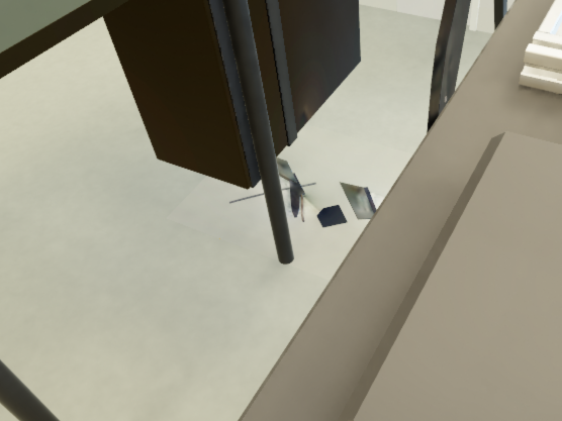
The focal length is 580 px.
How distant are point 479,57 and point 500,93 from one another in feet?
0.117

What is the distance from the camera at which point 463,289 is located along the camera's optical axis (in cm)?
16.8

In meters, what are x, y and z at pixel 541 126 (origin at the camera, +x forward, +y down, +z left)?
(0.269, -0.040, -0.124)

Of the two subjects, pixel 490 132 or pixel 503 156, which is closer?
pixel 503 156

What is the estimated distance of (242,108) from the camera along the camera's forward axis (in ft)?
2.962

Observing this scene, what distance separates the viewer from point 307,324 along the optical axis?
209mm

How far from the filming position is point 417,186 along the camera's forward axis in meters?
0.252

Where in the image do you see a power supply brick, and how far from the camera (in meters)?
[502, 305], 0.162 meters

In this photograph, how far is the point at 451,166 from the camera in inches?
10.16

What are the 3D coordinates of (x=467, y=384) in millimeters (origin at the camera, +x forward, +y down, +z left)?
(146, 46, -49)

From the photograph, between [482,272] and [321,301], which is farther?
[321,301]

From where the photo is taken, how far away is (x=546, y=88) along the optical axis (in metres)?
0.285

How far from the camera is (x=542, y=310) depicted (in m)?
0.159

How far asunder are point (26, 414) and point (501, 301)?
70.9cm

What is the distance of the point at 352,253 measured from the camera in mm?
229

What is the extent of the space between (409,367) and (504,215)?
6.6 centimetres

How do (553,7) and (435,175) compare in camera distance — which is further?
(553,7)

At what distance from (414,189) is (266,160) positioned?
722 mm
